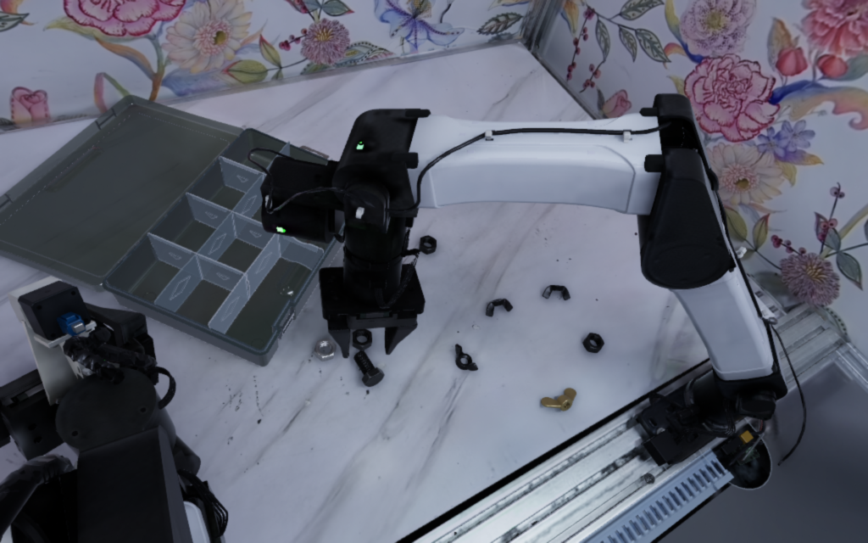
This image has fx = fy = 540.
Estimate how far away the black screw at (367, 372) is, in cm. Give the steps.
Actual span ~ 4.2 cm
Opposite edges: (354, 357), (378, 383)
Apparent span = sqrt((378 - 354)**2 + (383 - 357)**2) = 35 px
Distance from the camera = focal length * actual span / apparent span = 540 * 4.2 / 35 = 64.8 cm
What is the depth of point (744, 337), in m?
0.52
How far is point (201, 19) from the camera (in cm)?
80.2
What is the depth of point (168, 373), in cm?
36.7
